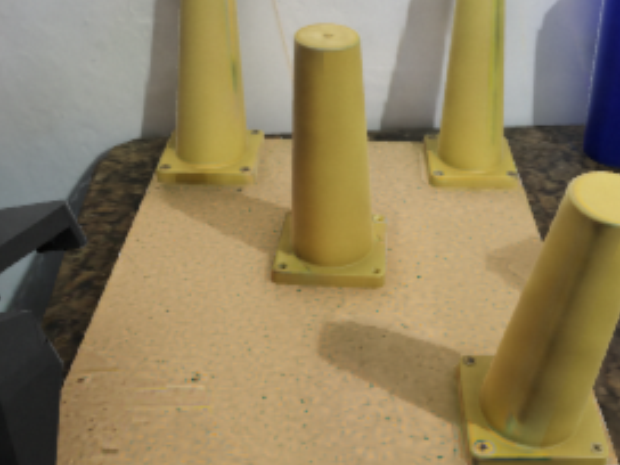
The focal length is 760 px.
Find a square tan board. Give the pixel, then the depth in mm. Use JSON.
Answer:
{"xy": [454, 317], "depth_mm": 406}

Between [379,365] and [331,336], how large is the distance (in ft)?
0.104

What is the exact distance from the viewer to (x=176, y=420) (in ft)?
1.182

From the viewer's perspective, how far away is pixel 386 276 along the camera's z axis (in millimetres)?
436

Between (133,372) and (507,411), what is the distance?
17.6cm

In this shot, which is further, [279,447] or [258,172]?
[258,172]

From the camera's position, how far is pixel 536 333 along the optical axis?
0.897ft

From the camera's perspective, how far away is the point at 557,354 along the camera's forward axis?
273 millimetres

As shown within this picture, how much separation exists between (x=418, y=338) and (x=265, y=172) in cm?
18.6

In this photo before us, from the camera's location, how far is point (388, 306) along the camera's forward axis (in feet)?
1.363

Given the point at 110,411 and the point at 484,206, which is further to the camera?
the point at 484,206

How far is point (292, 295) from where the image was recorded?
0.426m

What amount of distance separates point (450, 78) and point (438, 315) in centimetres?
17.9

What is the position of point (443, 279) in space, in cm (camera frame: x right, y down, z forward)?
(7.7, 2.7, 43.3)

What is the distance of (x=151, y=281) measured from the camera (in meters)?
0.438

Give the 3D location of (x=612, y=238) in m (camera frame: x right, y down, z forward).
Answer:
(0.093, 0.002, 0.222)

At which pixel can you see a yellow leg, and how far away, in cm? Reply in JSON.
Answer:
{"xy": [324, 117], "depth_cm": 34.9}

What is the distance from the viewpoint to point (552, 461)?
1.058ft

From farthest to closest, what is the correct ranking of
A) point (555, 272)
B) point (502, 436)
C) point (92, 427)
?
point (92, 427) → point (502, 436) → point (555, 272)
